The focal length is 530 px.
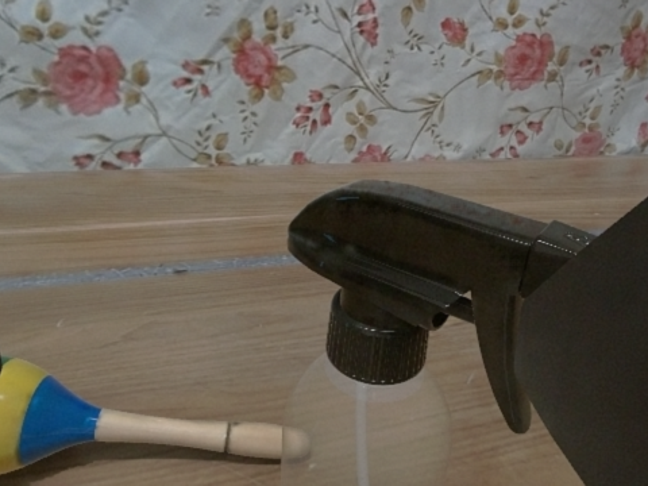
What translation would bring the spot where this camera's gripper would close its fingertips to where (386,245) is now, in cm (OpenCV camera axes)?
(2.7, -1.3, 6.8)

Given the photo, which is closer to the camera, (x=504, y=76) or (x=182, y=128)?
(x=182, y=128)

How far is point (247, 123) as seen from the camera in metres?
0.701

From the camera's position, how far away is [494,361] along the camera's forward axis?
0.136 m

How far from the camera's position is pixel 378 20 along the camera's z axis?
692 mm

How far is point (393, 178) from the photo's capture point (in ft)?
2.297

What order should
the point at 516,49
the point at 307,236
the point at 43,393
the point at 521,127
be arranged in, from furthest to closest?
the point at 521,127, the point at 516,49, the point at 43,393, the point at 307,236

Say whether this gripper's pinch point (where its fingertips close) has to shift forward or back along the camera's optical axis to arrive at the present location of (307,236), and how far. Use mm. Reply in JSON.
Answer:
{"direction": "forward", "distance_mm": 86}

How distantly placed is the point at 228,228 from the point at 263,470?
29.8cm

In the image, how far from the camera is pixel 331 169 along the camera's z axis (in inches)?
28.37

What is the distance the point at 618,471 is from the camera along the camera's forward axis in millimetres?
50

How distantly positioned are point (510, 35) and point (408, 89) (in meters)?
0.167

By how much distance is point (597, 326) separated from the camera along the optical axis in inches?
2.10

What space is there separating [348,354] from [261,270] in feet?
1.024

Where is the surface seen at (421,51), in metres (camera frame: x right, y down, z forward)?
(0.136, -0.265, 0.730)

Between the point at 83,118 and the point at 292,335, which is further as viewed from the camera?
the point at 83,118

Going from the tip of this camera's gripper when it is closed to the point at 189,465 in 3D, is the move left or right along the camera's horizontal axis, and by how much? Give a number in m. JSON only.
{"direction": "left", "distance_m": 0.060}

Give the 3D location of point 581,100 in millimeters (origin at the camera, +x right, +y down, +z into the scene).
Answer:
(403, -223, 822)

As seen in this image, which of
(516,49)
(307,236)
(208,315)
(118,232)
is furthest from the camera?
(516,49)

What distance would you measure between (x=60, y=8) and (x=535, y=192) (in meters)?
0.608

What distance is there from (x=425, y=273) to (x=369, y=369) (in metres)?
0.036

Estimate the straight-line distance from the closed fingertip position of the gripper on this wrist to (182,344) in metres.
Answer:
0.307

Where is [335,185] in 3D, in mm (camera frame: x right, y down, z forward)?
(15, -72, 665)

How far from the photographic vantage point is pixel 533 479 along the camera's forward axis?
0.915 ft

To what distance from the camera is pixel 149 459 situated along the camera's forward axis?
0.912 ft

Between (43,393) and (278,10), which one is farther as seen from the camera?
(278,10)

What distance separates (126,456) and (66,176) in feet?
1.508
